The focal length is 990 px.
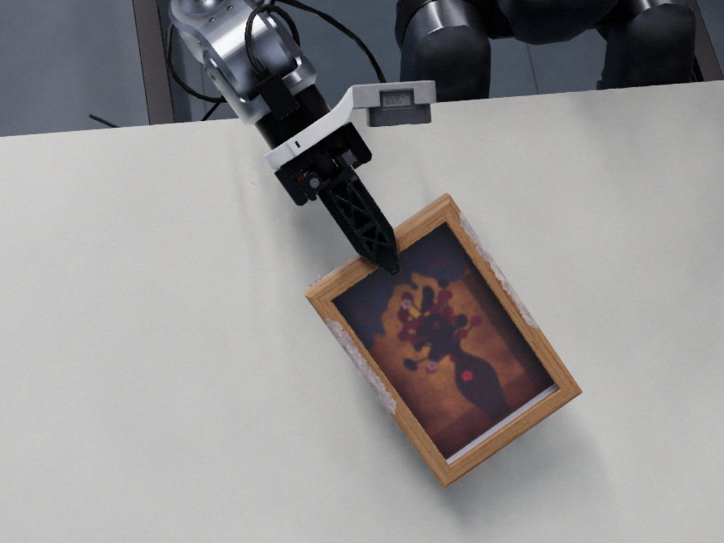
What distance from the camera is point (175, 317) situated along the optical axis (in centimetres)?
78.7

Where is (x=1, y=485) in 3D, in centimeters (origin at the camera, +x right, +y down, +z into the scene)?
(-26.0, 15.4, 73.7)

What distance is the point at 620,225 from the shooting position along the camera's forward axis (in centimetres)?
84.2

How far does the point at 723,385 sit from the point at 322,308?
0.355 m

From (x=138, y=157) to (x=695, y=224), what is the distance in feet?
1.571

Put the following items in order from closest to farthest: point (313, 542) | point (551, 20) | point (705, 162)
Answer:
point (313, 542)
point (705, 162)
point (551, 20)

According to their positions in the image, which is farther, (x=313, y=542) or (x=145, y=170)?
(x=145, y=170)

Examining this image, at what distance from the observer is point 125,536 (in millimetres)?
732

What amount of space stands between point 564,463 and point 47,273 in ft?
1.414

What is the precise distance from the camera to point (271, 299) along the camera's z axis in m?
0.797

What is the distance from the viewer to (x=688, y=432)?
787mm

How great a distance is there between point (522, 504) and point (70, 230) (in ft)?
1.366

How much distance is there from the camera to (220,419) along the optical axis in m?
0.764

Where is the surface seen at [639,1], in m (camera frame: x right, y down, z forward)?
(0.296, -0.288, 1.031)

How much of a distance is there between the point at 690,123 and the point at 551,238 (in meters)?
0.180

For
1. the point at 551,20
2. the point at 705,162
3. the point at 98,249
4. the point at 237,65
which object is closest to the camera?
the point at 237,65

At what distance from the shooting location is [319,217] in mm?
823

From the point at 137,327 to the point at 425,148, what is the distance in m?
0.282

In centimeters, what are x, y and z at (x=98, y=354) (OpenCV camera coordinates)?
(-20.1, 6.3, 77.3)

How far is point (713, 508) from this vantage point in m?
0.768

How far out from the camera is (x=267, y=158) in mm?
663

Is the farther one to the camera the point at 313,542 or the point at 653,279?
the point at 653,279
